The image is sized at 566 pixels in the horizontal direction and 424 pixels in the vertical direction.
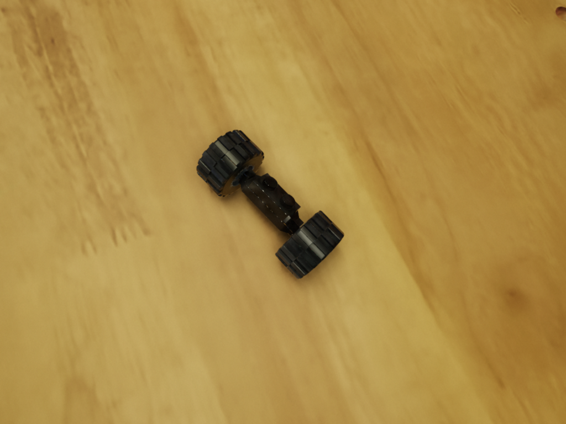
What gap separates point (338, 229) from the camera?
9.1 centimetres

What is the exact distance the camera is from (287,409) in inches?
3.63

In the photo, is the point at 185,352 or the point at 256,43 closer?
the point at 185,352

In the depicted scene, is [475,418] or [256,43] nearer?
[475,418]

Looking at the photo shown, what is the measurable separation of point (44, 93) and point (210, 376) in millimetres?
118

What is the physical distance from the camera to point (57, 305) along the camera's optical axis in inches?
3.64

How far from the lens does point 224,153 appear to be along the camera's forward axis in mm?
90

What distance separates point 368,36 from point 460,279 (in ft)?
0.363

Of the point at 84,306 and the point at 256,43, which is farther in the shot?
the point at 256,43

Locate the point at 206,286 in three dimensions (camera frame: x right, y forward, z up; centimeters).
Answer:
(-2.5, 9.9, -2.5)

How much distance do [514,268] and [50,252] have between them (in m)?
0.165

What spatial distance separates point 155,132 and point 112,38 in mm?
46

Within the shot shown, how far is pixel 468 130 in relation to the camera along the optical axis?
0.127 m

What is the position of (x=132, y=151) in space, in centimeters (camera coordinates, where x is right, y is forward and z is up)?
(-5.5, 10.8, 2.2)

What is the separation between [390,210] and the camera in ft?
0.371

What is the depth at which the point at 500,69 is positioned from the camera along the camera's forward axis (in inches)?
5.41

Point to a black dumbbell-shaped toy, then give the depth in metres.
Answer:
(223, 174), 0.090 metres

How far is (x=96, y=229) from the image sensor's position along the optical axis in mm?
100
